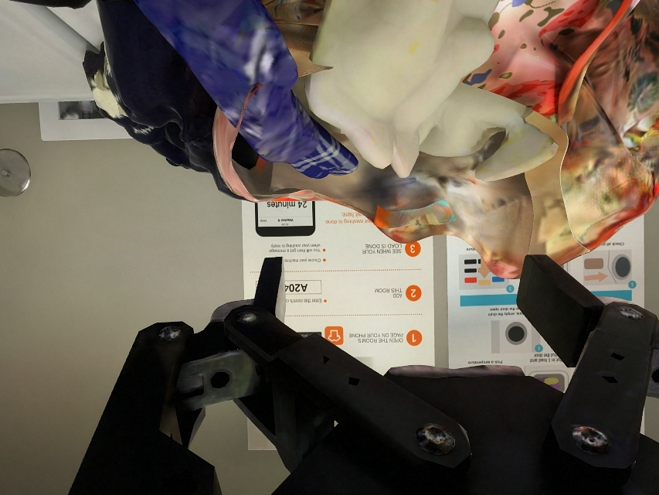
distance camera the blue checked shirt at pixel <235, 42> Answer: Approximately 9.5 in.
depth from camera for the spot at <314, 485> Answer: Approximately 2.8 in.
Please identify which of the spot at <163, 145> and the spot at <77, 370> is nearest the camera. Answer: The spot at <163, 145>.
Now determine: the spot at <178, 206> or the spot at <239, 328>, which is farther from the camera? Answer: The spot at <178, 206>.
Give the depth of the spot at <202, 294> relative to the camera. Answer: Approximately 36.0 in.
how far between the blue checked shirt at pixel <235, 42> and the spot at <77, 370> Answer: Approximately 36.3 in.
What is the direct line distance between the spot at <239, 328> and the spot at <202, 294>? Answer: Approximately 33.5 in.
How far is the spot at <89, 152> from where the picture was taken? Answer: Approximately 35.6 in.
